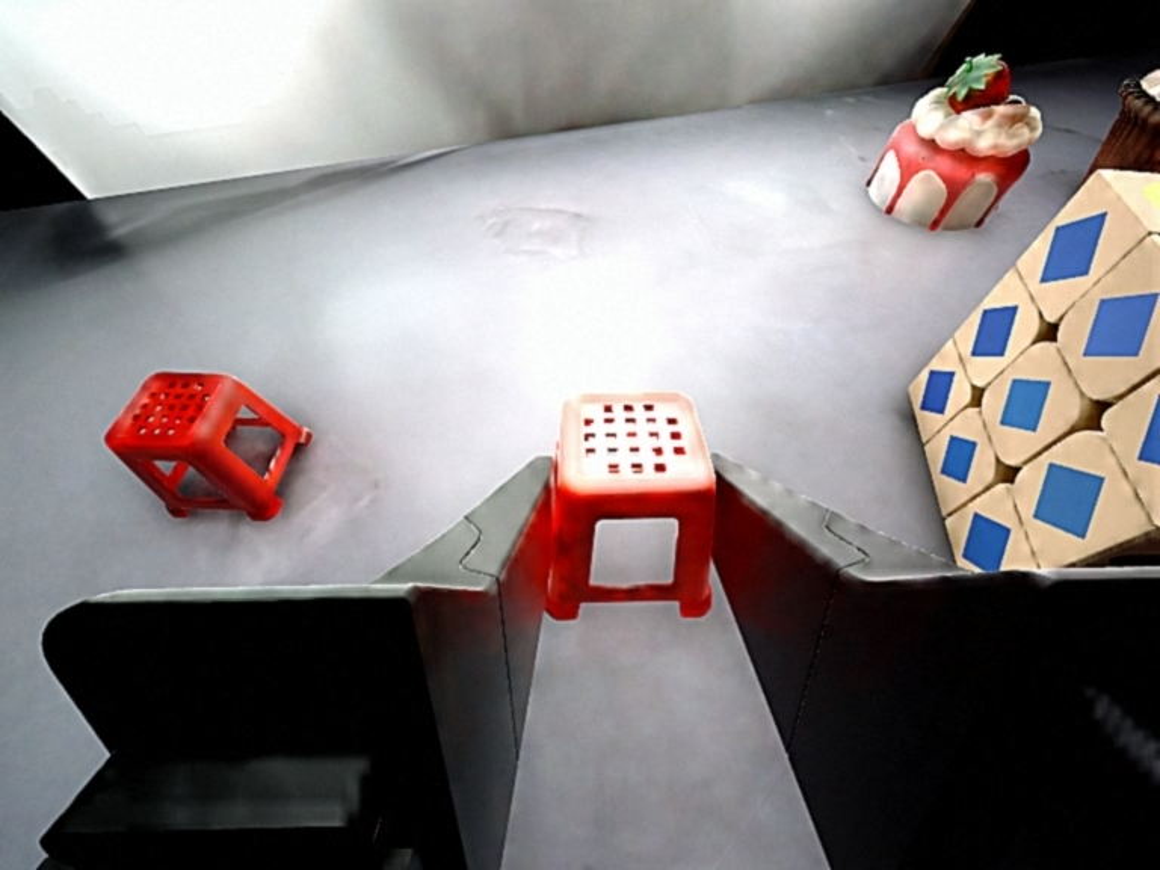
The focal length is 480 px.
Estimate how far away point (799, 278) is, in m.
0.236
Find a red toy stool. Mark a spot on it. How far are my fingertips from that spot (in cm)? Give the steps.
Where the fingertips would meet: at (616, 476), depth ~ 11.1 cm
Red toy stool: at (689, 499), depth ~ 8.5 cm
Forward = object depth - fingertip depth = 8.5 - 11.1 = -2.6 cm
Right of the fingertips ~ 1.1 cm
Down from the fingertips ~ 0.2 cm
Distance = sqrt(forward**2 + right**2 + down**2) = sqrt((-2.6)**2 + 1.1**2 + 0.2**2) = 2.8 cm
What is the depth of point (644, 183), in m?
0.288
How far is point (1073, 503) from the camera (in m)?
0.117
